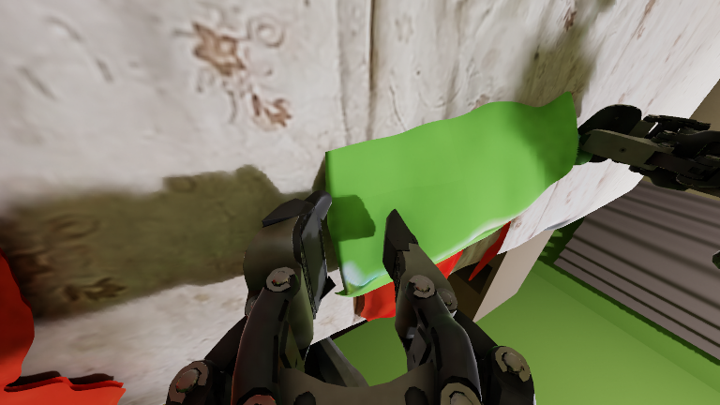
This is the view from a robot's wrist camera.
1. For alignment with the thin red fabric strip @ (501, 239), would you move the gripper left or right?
Right.
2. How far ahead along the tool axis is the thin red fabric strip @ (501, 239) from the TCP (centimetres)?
Approx. 11.3cm.
